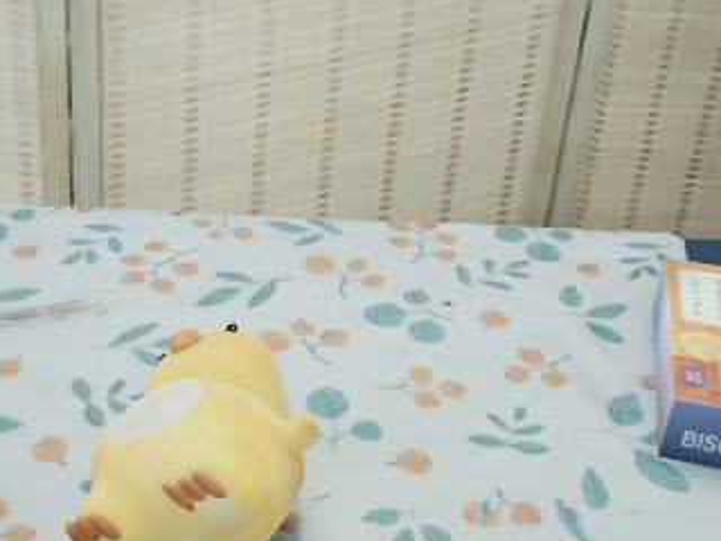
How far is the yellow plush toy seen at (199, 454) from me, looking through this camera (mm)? Approximately 641 mm.
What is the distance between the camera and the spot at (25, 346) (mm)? Maybe 890 mm.
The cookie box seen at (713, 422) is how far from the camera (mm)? The camera is 823 mm from the cookie box seen at (713, 422).
